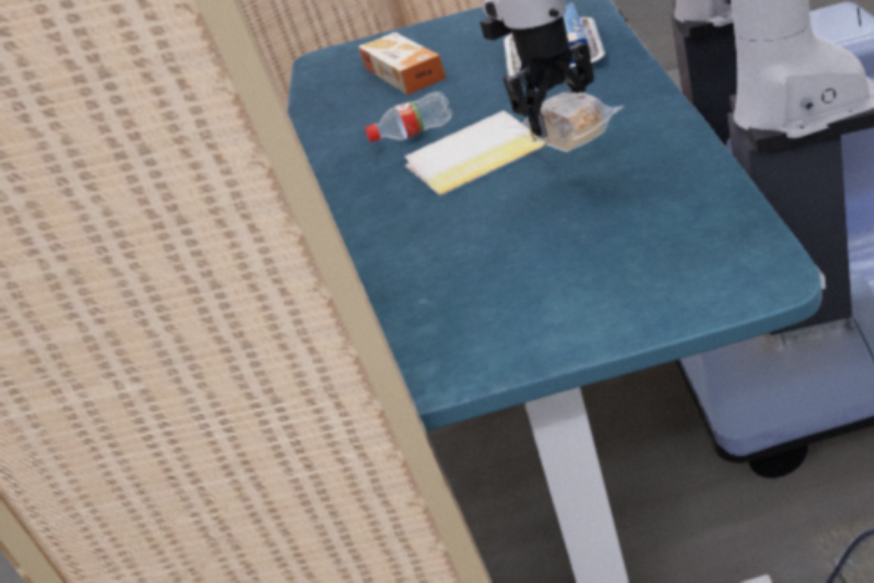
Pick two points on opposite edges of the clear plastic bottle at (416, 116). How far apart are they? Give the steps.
Actual size ~ 12.7 cm
Endpoints: (378, 131), (447, 105)
Apparent size = sqrt((447 - 378)**2 + (131 - 105)**2) = 74 px
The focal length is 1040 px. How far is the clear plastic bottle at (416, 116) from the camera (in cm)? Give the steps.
Depth = focal length * actual size / apparent size = 1040 * 12.7 / 74 = 178.5 cm
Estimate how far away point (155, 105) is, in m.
0.930
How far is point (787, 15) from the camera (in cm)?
146.8
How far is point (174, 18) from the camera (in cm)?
89.2
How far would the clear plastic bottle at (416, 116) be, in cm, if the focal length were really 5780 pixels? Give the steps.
Depth = focal length * actual size / apparent size = 5780 * 12.7 / 74 = 992.0 cm
